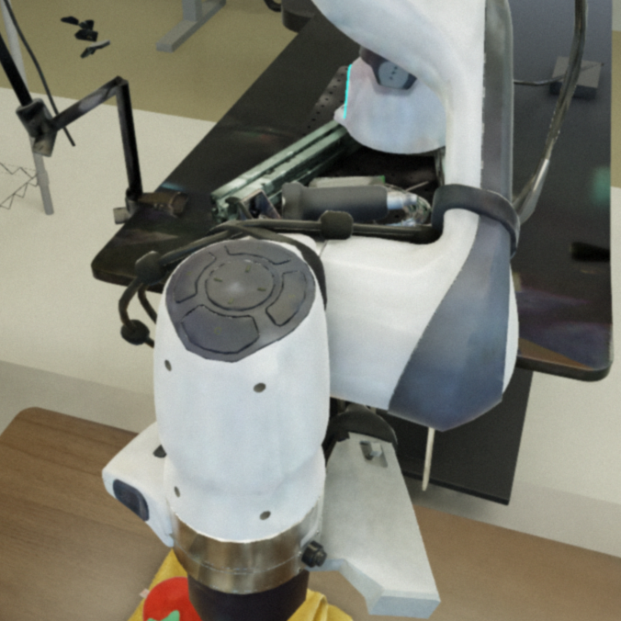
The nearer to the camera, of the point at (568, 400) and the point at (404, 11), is the point at (404, 11).
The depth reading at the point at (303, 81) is 4.5 feet.
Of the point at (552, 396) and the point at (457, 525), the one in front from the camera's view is the point at (457, 525).
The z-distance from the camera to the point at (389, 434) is 1.8 feet.
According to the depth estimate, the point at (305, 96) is 4.3 feet from the camera.
